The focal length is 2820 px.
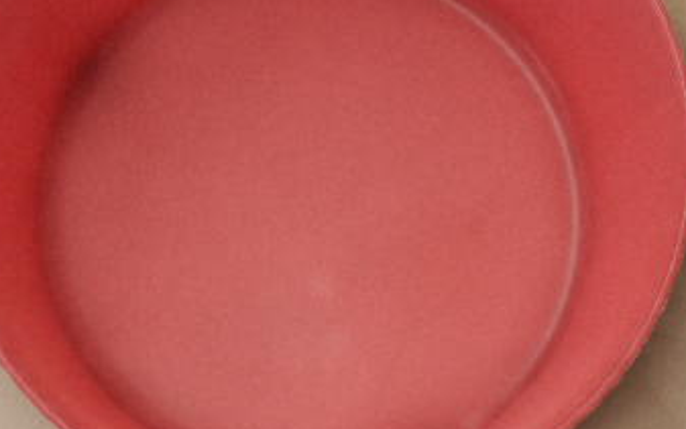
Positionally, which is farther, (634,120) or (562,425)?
(634,120)

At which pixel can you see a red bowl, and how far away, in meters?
(430,118), 0.482 meters

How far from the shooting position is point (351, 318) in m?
0.473

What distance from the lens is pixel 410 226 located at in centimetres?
47.7

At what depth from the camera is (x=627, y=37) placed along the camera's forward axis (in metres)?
0.452

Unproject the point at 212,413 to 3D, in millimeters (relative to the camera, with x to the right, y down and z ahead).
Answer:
(-22, 33, 469)

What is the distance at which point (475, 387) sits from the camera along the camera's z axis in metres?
0.471

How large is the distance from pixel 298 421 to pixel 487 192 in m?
0.051

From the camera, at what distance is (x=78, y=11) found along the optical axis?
18.53 inches

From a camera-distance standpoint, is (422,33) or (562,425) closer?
(562,425)

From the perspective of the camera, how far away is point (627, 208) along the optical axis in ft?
1.510

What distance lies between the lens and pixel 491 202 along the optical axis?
478mm

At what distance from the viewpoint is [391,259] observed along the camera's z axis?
0.476 m

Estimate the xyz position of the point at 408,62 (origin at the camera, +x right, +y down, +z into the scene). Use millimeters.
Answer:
(11, -26, 484)

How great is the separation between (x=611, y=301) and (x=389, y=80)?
0.059 meters

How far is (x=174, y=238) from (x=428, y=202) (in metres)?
0.044

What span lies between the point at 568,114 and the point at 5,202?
9.7 centimetres
